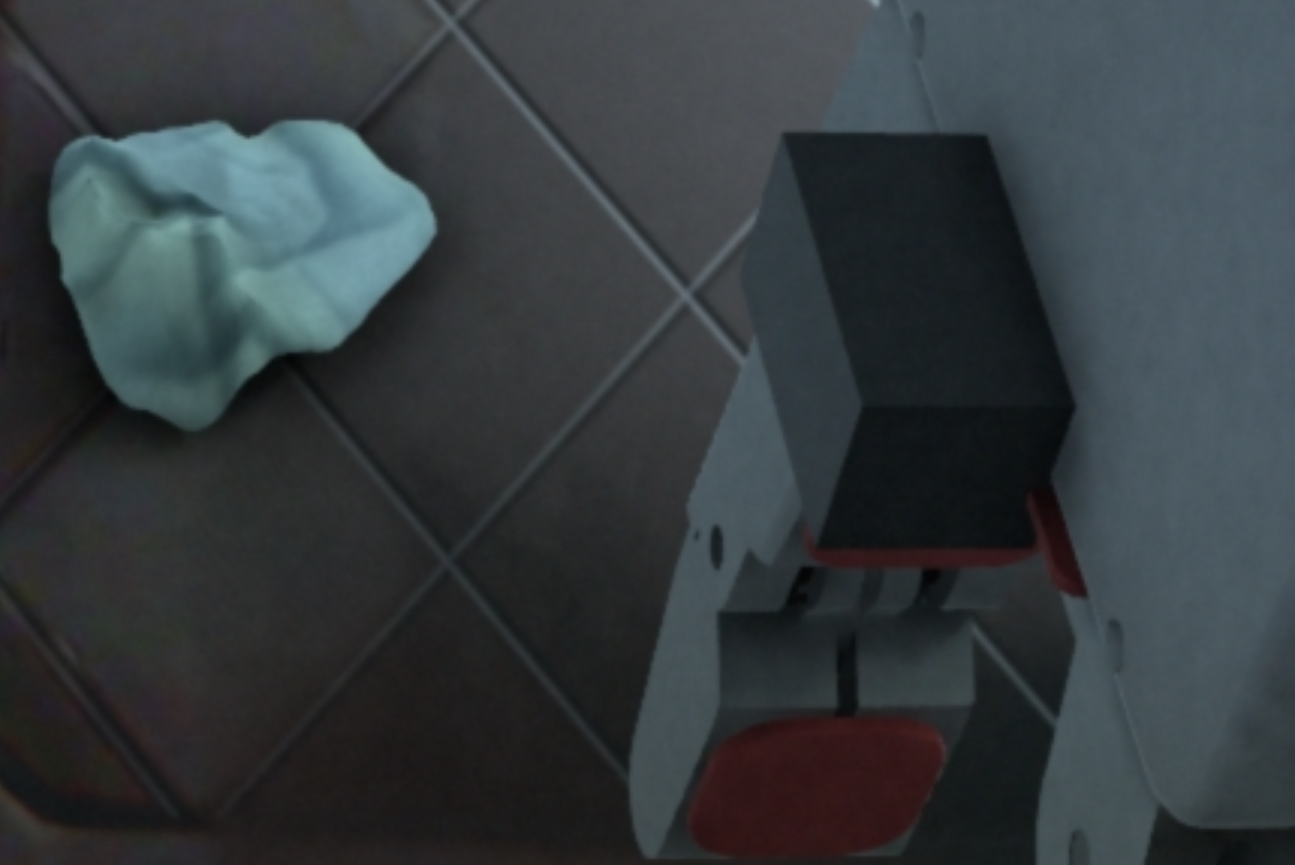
Question: Not the length, the width: how wide is the crumpled light blue cloth at (185, 299)?
Answer: 62 millimetres

